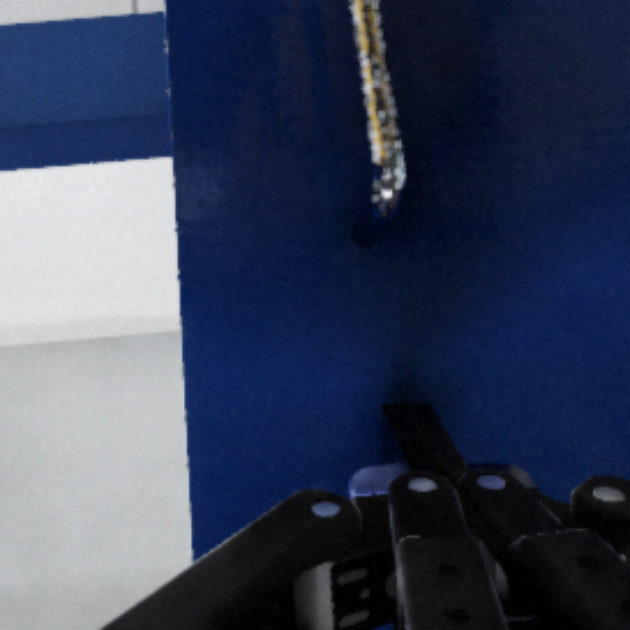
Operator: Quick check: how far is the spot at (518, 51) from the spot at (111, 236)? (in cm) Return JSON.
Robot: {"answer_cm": 23.1}
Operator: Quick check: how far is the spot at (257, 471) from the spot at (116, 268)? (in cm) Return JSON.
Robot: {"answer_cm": 27.8}
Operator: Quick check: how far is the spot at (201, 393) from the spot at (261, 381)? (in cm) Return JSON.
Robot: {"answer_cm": 1.5}
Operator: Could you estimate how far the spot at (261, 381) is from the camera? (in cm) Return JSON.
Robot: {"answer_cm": 17.4}
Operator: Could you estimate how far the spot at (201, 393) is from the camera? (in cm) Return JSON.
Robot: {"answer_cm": 17.0}
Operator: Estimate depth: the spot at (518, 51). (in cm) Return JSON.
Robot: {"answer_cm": 21.5}
